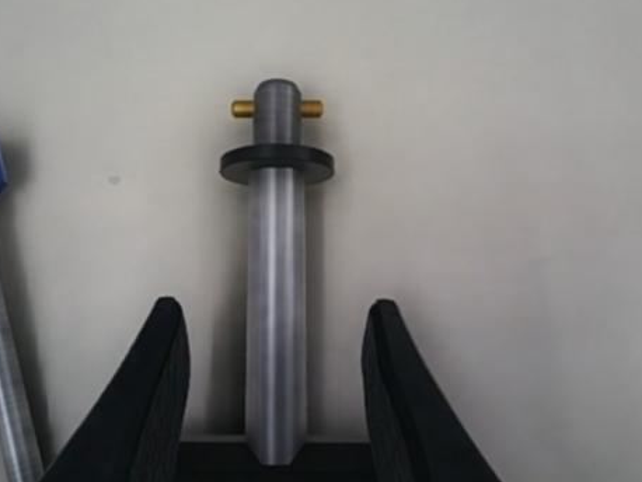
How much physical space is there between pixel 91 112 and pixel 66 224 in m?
0.038

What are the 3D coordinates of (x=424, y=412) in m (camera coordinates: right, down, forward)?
(0.017, 0.028, 0.089)

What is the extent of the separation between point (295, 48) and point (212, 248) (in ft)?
0.241

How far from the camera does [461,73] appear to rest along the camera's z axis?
171 mm

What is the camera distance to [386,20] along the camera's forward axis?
17.4 centimetres

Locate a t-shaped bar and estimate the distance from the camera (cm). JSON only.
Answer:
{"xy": [233, 475], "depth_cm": 12.4}

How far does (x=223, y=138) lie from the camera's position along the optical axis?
161 mm

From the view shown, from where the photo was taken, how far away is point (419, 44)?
17.3cm

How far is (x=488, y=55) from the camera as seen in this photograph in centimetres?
17.3

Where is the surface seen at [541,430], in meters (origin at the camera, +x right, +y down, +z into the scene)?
(0.058, 0.050, 0.148)

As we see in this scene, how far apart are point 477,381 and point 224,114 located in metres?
0.109

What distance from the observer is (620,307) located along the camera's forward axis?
0.157m

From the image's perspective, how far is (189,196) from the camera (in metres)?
0.156

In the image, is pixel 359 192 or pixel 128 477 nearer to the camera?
pixel 128 477

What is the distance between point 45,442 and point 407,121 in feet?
0.460

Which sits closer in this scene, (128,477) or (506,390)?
(128,477)

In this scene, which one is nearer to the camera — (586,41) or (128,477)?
(128,477)

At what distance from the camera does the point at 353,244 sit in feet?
0.512
